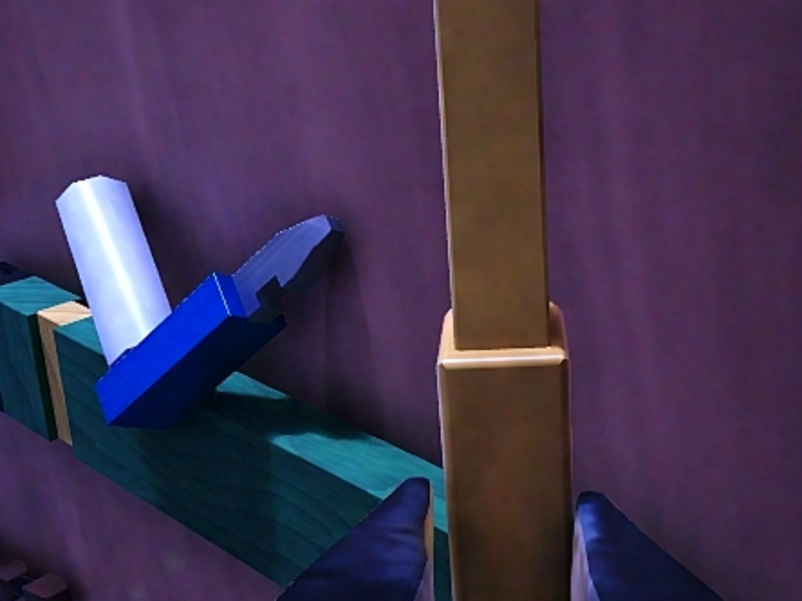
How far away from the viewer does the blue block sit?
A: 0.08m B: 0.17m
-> B
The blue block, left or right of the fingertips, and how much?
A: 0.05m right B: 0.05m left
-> B
